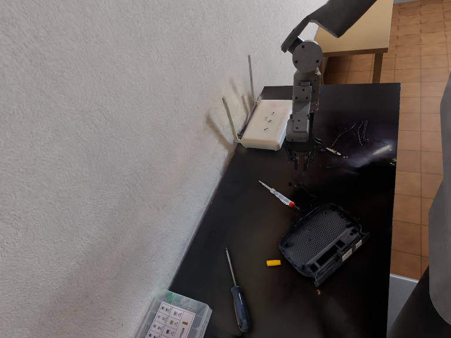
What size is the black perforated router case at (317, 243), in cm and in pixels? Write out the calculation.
True size: about 17.8 cm
Edge pixels: (294, 266), (350, 213)
Size in pixels = sqrt((350 - 294)^2 + (266 - 213)^2) = 77 px
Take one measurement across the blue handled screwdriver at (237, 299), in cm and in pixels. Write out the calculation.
True size: about 17.8 cm
Edge pixels: (226, 251), (246, 332)
Size in pixels = sqrt((246 - 226)^2 + (332 - 251)^2) = 83 px
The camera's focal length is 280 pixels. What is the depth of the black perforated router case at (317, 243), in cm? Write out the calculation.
Depth = focal length * true size / size in pixels = 280 * 17.8 / 77 = 64.7 cm
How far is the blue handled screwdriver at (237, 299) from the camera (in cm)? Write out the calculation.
Depth = focal length * true size / size in pixels = 280 * 17.8 / 83 = 60.0 cm
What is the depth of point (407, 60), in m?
2.039
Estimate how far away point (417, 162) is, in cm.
150.5
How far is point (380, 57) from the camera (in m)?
1.558
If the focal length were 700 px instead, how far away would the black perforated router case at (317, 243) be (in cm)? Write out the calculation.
Depth = focal length * true size / size in pixels = 700 * 17.8 / 77 = 161.8 cm
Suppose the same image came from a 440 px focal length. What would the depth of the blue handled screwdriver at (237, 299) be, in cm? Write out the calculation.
Depth = focal length * true size / size in pixels = 440 * 17.8 / 83 = 94.4 cm
